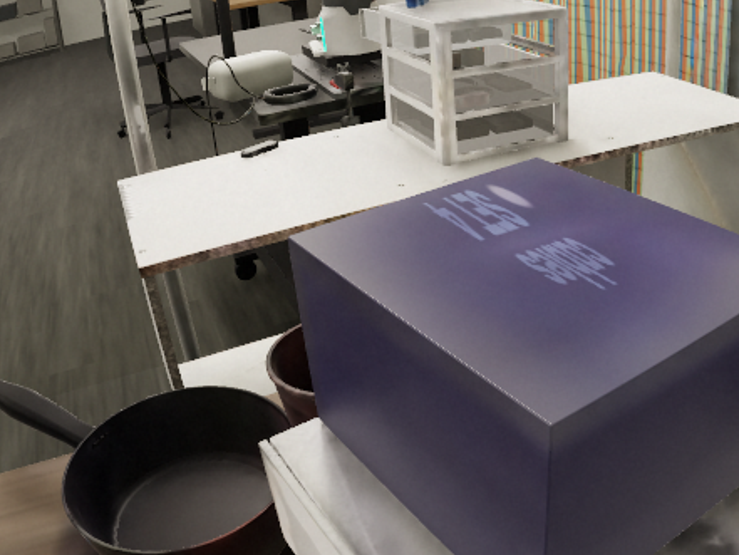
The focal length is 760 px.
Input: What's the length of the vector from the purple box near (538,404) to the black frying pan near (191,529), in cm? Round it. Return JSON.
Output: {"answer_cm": 37}
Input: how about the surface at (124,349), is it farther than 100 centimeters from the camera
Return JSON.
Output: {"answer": true}
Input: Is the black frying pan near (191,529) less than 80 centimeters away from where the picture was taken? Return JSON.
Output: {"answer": true}
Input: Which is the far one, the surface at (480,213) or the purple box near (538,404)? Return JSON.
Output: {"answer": "surface at (480,213)"}
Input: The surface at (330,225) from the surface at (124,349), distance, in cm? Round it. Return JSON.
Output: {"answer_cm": 202}
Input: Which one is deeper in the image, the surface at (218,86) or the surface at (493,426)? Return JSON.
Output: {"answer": "surface at (218,86)"}
